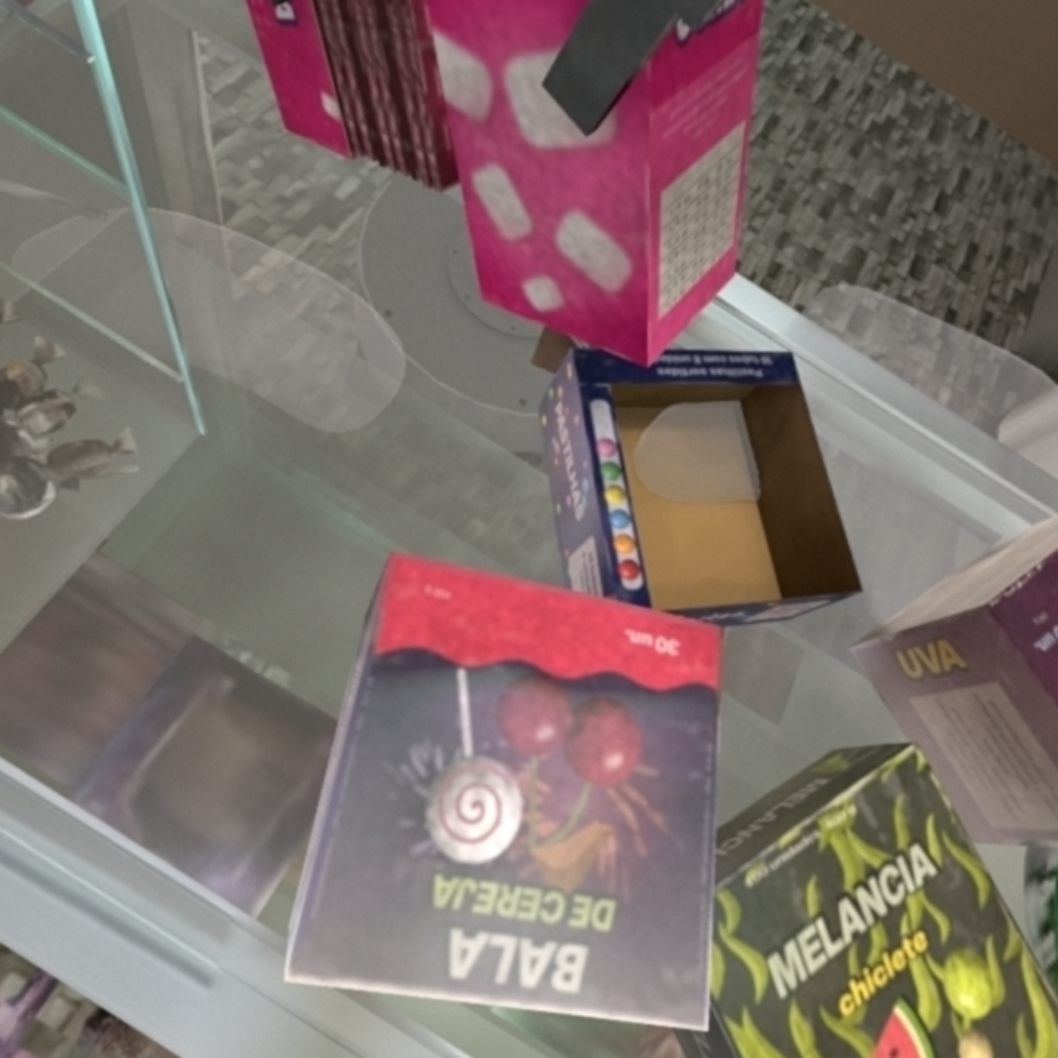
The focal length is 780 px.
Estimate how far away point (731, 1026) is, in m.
0.265
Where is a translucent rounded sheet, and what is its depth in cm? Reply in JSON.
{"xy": [216, 273], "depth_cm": 37.5}
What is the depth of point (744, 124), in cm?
21.9
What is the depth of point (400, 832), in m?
0.218
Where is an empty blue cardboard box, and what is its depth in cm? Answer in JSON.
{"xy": [585, 402], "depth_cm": 34.5}
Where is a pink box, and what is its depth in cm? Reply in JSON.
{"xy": [291, 73], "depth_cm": 33.7}
